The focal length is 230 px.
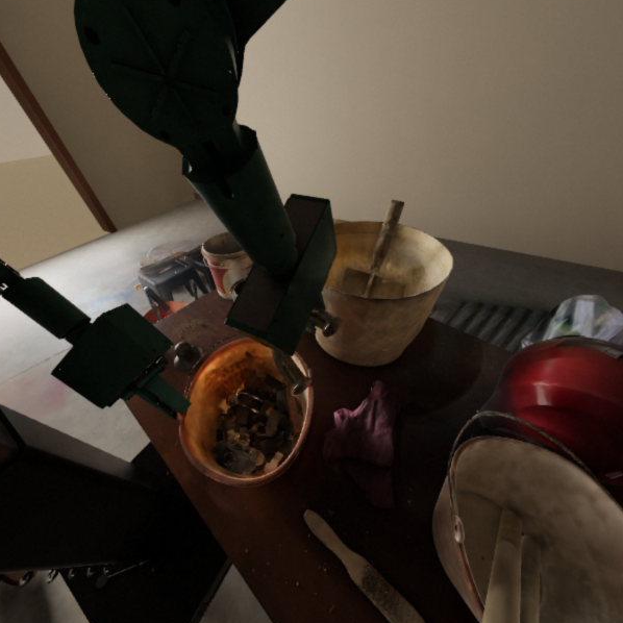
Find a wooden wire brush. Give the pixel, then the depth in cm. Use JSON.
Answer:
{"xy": [400, 618], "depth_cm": 31.7}

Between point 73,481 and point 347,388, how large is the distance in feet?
1.75

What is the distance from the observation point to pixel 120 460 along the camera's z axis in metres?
0.52

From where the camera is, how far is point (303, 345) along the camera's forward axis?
69.6 centimetres

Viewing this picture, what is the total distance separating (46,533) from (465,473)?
0.68 meters

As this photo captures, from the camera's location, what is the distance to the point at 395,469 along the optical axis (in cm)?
46.1

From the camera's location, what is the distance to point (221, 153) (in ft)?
0.38

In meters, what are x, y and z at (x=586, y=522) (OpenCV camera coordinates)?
(0.381, 0.294, 0.313)

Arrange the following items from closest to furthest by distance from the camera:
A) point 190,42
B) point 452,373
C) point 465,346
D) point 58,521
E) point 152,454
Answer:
1. point 190,42
2. point 58,521
3. point 452,373
4. point 465,346
5. point 152,454

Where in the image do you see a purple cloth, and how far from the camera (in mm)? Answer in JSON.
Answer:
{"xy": [366, 445], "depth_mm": 465}

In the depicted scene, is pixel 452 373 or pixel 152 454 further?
pixel 152 454

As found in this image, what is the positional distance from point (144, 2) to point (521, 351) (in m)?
0.67

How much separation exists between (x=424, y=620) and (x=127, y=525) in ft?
1.89

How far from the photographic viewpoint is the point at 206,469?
0.31m

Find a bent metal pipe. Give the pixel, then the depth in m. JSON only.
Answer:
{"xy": [289, 374], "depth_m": 0.352}

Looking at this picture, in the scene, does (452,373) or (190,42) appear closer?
(190,42)

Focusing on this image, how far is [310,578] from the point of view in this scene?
13.83 inches

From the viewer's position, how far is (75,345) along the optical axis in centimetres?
30.5

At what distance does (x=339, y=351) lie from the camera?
602 millimetres

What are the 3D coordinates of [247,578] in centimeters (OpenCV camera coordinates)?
(-10.3, 43.2, 35.0)
